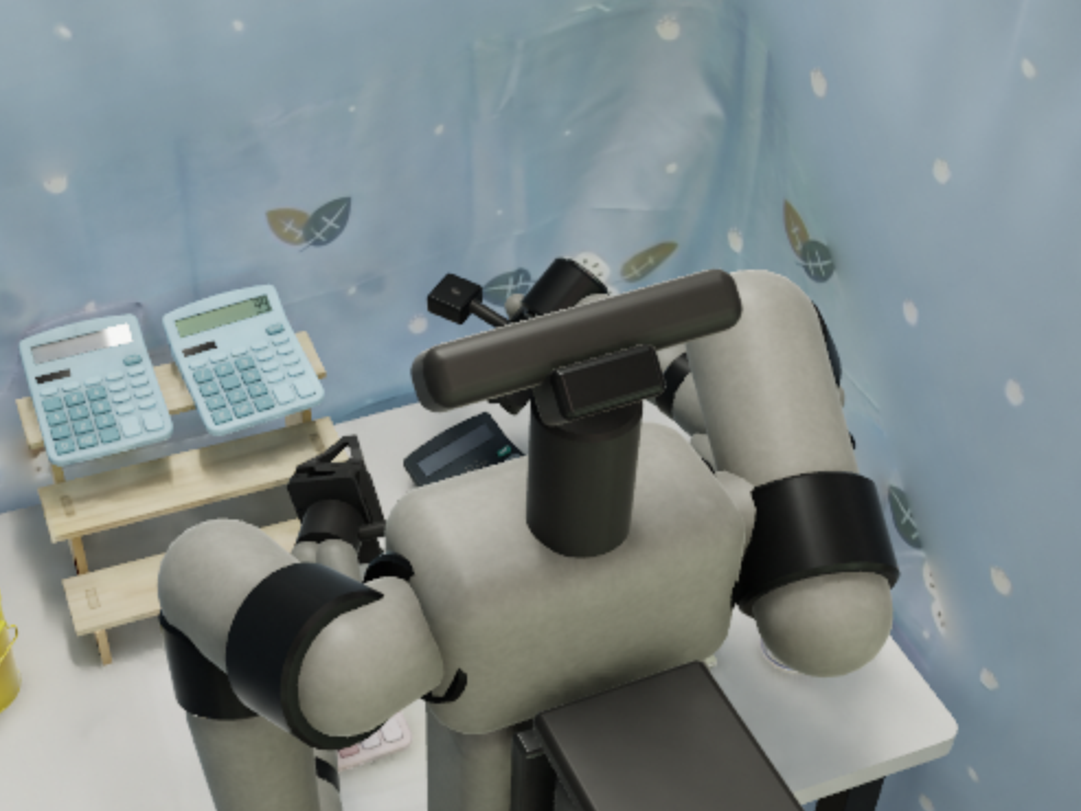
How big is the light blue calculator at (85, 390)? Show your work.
Real size ≈ 12.0 cm
Opposite edges: (33, 405), (153, 372)
Size in the image = √((153 - 33)² + (405 - 372)²) = 124 px
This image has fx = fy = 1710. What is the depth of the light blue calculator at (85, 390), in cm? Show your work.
Distance from the camera = focal length × real size / size in the image = 1710 × 12.0 / 124 = 165.5 cm
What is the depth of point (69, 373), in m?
1.668
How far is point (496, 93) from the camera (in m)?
1.709
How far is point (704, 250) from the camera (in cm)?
183.3
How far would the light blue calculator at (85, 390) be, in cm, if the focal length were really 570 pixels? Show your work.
Distance from the camera = focal length × real size / size in the image = 570 × 12.0 / 124 = 55.2 cm
